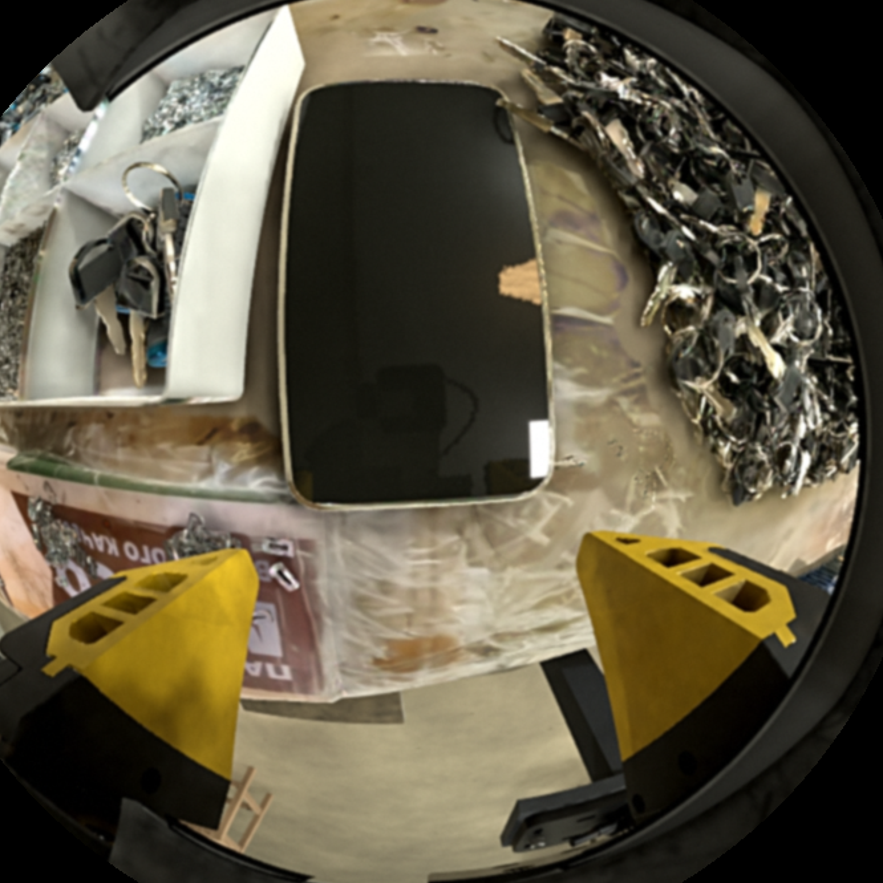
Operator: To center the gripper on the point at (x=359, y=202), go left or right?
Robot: left
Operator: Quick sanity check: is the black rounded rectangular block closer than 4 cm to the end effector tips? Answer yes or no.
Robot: No
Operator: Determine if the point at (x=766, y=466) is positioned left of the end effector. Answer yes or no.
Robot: No
